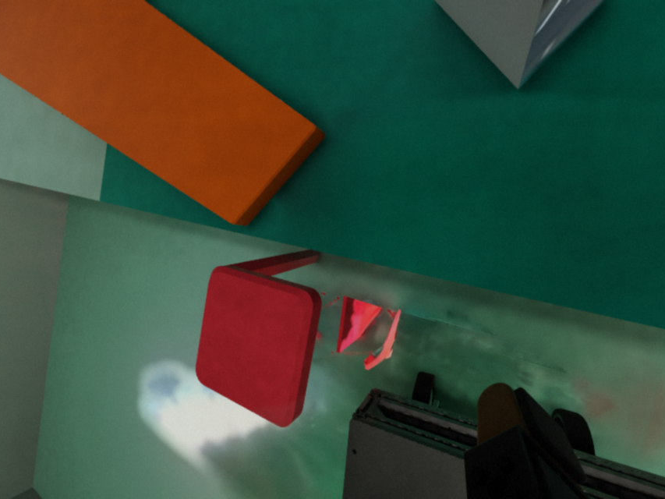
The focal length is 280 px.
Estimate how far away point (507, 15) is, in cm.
10.8
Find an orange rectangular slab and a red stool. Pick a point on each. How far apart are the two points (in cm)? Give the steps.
Orange rectangular slab: at (190, 114), depth: about 21.0 cm
Red stool: at (258, 309), depth: about 51.4 cm
Gap across the image: about 22.1 cm
Depth gap = 51.4 - 21.0 = 30.4 cm
Distance = sqrt(gap across the image^2 + depth gap^2) = sqrt(22.1^2 + 30.4^2) = 37.6 cm
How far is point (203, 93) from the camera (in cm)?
20.5
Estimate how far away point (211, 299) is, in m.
0.57
